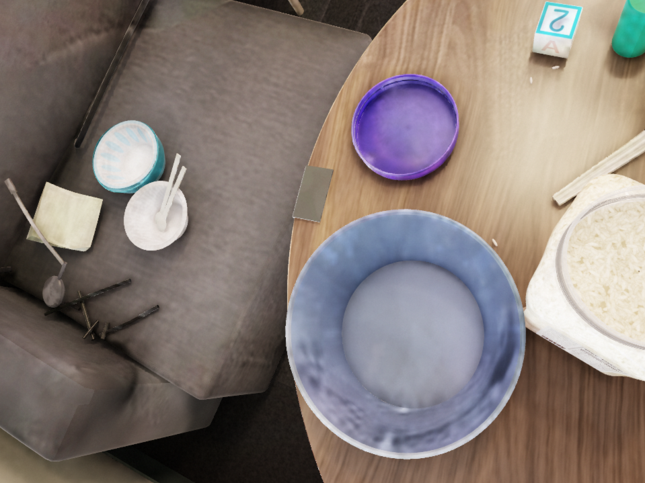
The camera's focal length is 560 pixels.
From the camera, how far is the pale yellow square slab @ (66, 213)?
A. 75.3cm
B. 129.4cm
B
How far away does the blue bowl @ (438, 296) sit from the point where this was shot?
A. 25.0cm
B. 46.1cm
B
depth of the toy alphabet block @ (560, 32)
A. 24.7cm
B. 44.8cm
B
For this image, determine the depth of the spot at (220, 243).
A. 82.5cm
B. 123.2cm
B
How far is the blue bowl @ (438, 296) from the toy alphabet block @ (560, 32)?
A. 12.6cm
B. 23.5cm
B
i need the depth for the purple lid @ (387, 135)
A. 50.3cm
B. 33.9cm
A
